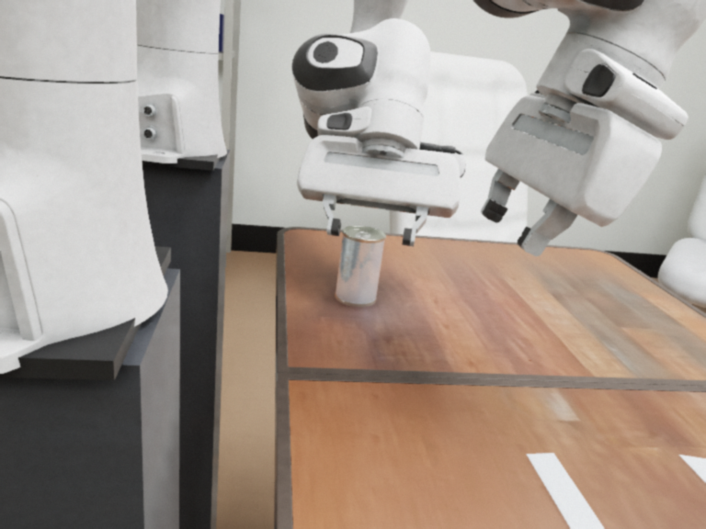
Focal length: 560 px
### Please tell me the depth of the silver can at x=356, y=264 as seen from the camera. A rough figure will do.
About 0.67 metres

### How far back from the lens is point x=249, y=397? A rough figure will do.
About 1.71 metres

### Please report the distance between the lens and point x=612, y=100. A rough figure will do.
About 0.39 metres

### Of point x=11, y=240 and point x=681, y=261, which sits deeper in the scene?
Point x=681, y=261

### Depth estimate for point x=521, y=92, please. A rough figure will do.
About 1.79 metres

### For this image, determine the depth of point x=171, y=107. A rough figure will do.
About 0.73 metres

